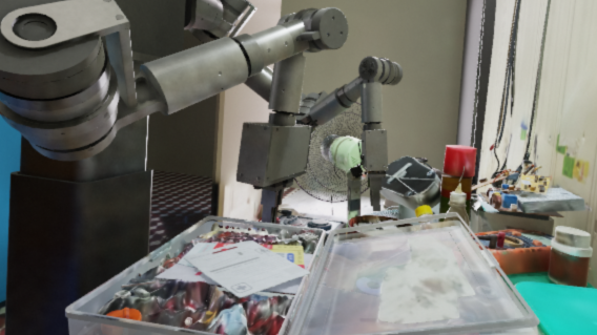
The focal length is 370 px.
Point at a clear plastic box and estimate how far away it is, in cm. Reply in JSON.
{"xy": [431, 299], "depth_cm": 29.6}
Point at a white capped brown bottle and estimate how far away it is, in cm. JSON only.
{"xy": [565, 265], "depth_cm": 51.6}
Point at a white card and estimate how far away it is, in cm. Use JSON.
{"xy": [234, 275], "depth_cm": 35.0}
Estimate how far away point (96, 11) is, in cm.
27.0
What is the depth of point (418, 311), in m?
0.282
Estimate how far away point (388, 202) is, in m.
1.620
